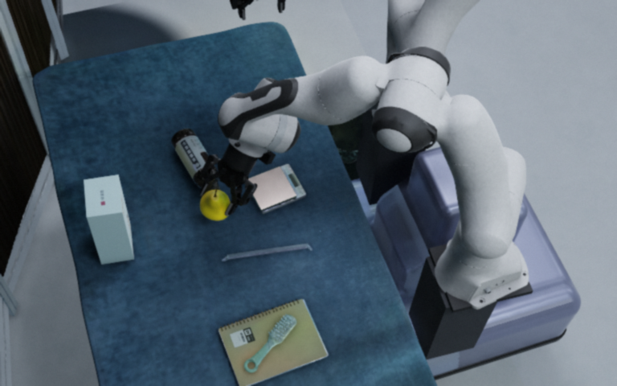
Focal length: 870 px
[INFO] the tan spiral notebook at column 308, row 346 z distance from camera: 1.97 m.
[INFO] the digital scale at column 273, row 182 z distance from camera: 2.19 m.
[INFO] the green long handled brush at column 285, row 329 z distance from camera: 1.98 m.
[INFO] the wrapped straw at column 244, row 254 z distance from camera: 2.09 m.
[INFO] the yellow pear at column 210, row 209 z distance from camera: 2.04 m.
